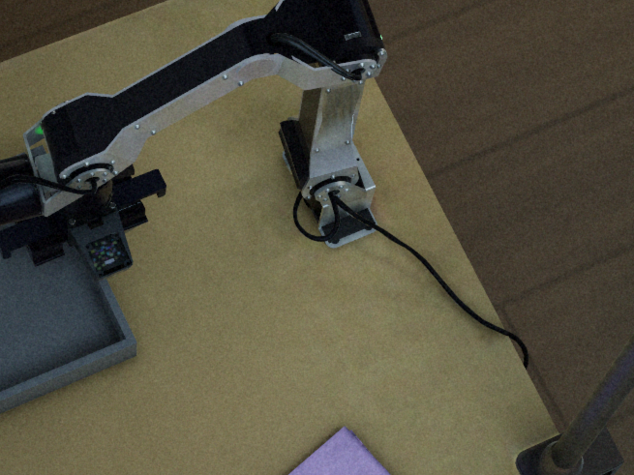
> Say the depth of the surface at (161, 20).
2.30 metres
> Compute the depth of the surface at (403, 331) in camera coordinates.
2.20 metres
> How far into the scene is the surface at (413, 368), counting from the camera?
2.19 metres
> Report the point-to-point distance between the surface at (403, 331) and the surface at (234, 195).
0.22 metres
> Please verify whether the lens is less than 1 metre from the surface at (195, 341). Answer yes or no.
no
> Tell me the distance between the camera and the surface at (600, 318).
2.94 metres
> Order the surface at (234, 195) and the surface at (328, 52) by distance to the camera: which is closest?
the surface at (328, 52)
